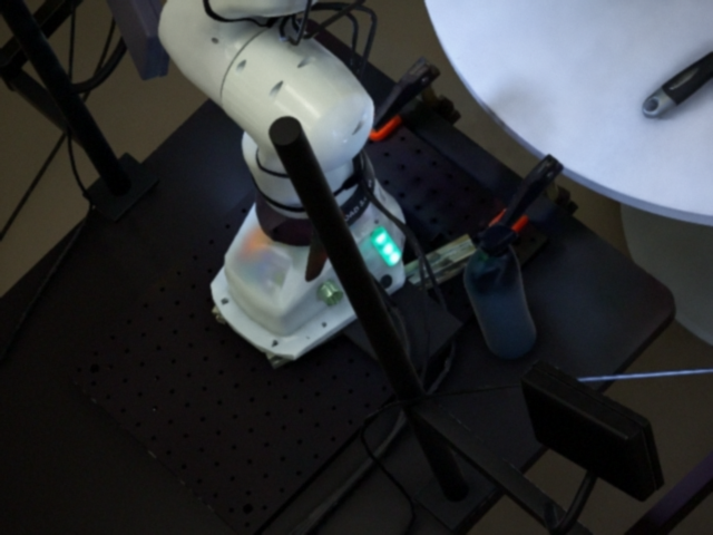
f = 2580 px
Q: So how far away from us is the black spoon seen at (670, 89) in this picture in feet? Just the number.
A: 9.4
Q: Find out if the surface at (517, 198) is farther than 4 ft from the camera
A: yes
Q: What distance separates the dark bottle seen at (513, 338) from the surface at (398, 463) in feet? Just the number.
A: 0.6
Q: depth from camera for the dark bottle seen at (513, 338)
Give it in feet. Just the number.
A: 8.8
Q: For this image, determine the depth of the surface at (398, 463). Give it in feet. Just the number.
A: 8.8
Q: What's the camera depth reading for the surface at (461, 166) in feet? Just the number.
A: 9.3
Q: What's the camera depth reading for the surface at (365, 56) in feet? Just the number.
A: 8.3
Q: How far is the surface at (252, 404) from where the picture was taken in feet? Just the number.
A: 9.0
